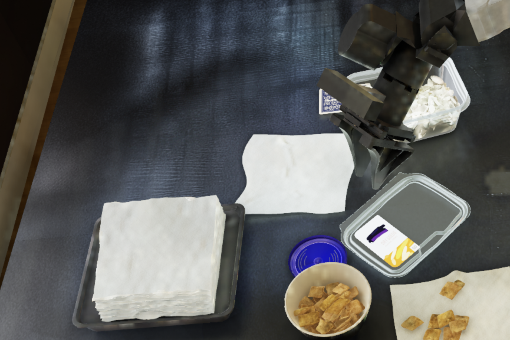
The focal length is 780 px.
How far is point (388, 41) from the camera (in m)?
0.98
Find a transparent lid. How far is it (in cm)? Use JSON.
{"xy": [411, 215], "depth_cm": 115.1}
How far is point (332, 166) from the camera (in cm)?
123.9
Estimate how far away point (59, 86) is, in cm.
267.6
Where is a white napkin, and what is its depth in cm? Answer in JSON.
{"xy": [280, 179], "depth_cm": 124.0}
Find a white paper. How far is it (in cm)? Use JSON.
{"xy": [490, 298], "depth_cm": 104.7}
